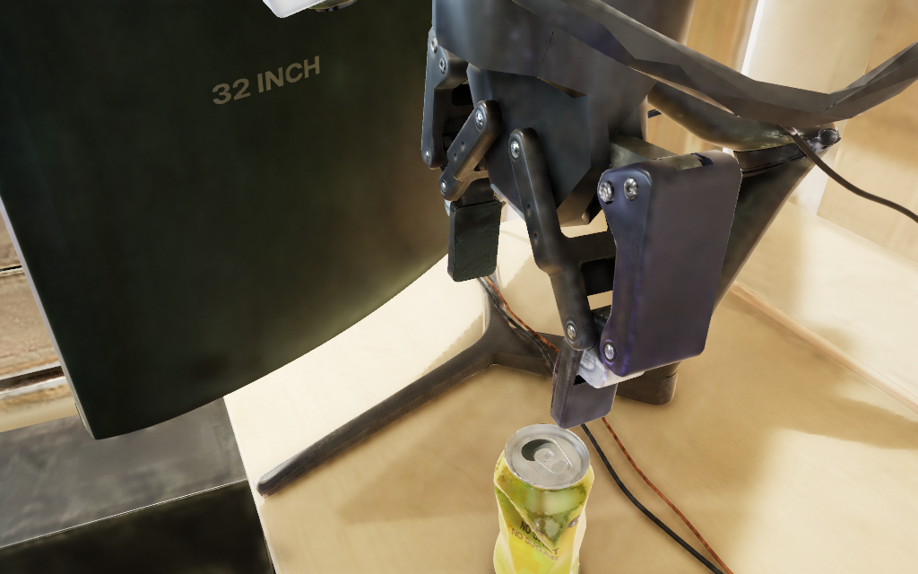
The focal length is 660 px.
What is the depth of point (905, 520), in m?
0.524
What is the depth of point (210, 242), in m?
0.382
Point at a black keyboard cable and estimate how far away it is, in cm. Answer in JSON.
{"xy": [631, 498], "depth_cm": 53.4}
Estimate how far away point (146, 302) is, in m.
0.380
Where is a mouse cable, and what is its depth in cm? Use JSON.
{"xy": [683, 518], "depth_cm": 51.5}
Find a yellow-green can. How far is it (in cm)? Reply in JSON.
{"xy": [550, 459], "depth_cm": 41.9}
